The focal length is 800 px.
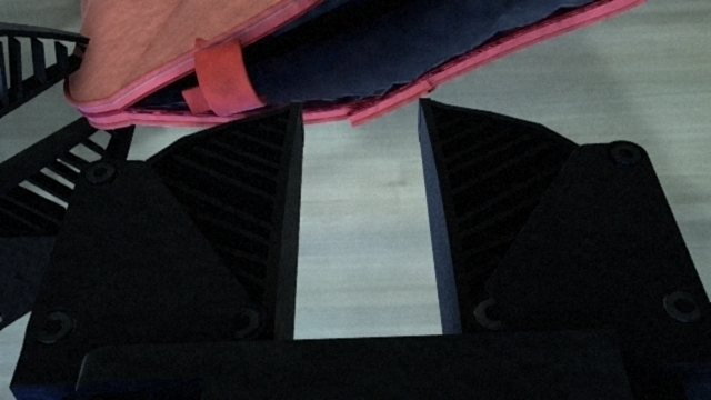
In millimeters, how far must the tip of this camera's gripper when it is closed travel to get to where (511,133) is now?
46

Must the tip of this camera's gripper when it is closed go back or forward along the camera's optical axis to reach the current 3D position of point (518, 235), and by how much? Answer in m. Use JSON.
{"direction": "back", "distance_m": 0.061}

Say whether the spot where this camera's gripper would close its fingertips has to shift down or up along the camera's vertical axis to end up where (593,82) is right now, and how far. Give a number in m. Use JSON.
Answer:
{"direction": "up", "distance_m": 0.024}

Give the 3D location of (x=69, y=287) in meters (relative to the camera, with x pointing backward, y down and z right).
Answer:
(-0.134, 0.015, -0.048)

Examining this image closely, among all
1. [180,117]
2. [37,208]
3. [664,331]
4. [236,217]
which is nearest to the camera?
[664,331]

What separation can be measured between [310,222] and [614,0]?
0.188m

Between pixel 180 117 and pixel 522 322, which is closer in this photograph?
pixel 522 322

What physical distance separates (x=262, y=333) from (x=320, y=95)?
135 mm

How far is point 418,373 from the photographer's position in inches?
4.04

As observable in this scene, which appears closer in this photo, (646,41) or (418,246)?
(646,41)

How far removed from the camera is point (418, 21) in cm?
30.0

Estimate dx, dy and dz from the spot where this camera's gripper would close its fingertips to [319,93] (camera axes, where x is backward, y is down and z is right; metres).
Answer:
(-0.053, -0.006, -0.012)

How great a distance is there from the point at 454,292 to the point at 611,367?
37 millimetres

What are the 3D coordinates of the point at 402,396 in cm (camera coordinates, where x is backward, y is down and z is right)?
(-10.0, 2.5, 0.6)

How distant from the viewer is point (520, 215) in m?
0.148

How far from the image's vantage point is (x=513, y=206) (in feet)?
0.504

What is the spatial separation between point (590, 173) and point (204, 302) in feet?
0.242

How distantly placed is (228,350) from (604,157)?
0.083m

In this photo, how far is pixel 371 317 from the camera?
0.413 m

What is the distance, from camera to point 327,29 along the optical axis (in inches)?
12.97

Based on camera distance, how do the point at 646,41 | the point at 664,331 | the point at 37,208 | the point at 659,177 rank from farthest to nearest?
the point at 659,177 > the point at 646,41 > the point at 37,208 > the point at 664,331

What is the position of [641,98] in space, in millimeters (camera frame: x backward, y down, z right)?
(-359, -46, 128)

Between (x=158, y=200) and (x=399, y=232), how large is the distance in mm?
248

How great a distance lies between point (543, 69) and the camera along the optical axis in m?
0.350

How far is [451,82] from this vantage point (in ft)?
1.150

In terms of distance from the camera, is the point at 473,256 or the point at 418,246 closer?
the point at 473,256

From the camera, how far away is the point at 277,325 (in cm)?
13.3
